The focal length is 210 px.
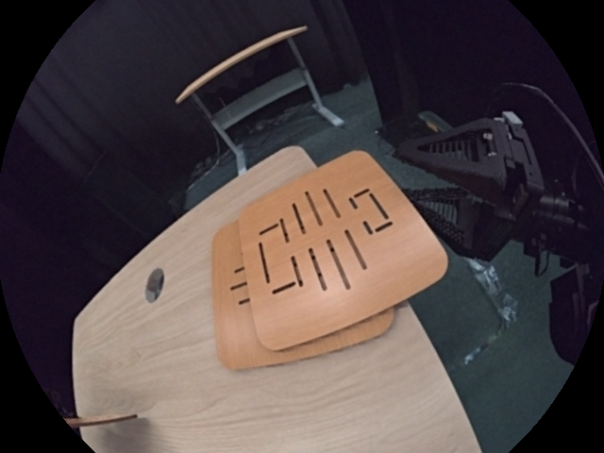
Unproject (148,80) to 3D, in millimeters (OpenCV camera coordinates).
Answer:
(-1243, -1182, 1097)

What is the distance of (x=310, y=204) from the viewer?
183 millimetres

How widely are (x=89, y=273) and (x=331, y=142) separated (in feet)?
6.717

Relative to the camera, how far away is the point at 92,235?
1.019m

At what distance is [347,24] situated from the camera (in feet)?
3.773

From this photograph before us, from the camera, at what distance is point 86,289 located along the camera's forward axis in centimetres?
86.2

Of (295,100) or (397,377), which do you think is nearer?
(397,377)

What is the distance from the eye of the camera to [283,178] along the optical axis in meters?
0.222

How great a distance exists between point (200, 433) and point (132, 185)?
63.91 inches

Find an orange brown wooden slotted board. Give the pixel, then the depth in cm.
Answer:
[422,262], 11.9 cm

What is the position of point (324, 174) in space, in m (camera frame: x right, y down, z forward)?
(0.020, -0.048, 0.190)

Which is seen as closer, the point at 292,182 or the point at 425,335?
the point at 425,335

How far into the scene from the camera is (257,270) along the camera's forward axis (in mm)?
164

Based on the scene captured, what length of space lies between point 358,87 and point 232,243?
199.7 cm

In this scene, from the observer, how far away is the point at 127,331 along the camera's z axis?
7.96 inches

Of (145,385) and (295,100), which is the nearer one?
(145,385)

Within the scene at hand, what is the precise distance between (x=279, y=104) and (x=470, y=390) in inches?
90.88

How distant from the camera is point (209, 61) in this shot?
1243 millimetres
